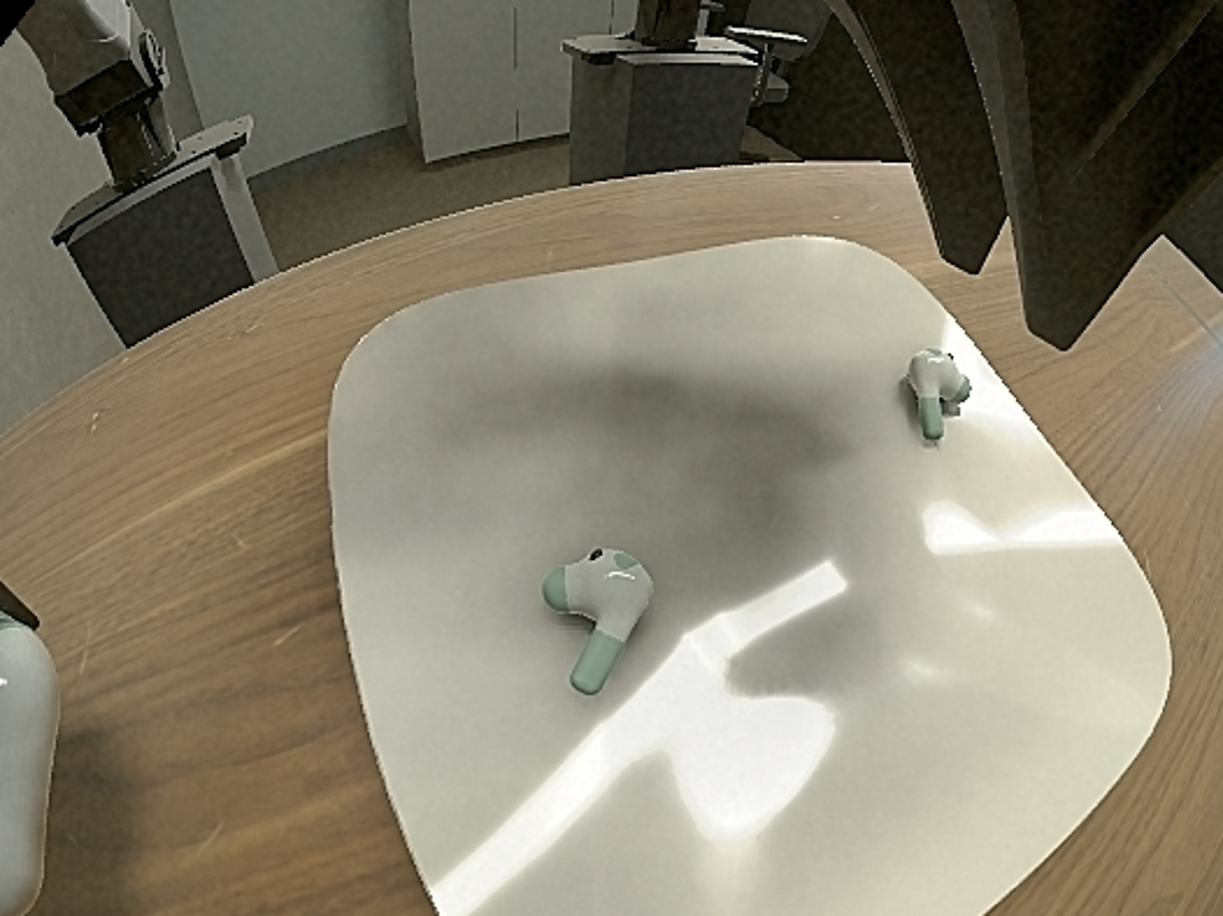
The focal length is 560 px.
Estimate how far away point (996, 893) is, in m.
0.092
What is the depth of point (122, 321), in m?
0.294
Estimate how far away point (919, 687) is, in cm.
12.6
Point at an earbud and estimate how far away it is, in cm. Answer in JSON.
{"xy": [626, 584], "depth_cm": 11.6}
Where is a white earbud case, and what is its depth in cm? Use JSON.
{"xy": [45, 661], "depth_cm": 5.5}
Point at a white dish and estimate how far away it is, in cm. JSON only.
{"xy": [824, 847], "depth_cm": 10.1}
